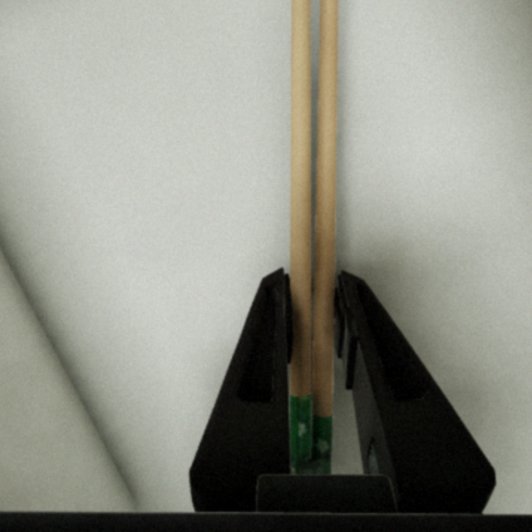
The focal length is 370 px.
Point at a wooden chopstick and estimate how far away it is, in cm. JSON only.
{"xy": [310, 448], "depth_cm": 11.6}
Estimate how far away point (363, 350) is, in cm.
8.8
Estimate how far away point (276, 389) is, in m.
0.08
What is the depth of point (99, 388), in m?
0.15
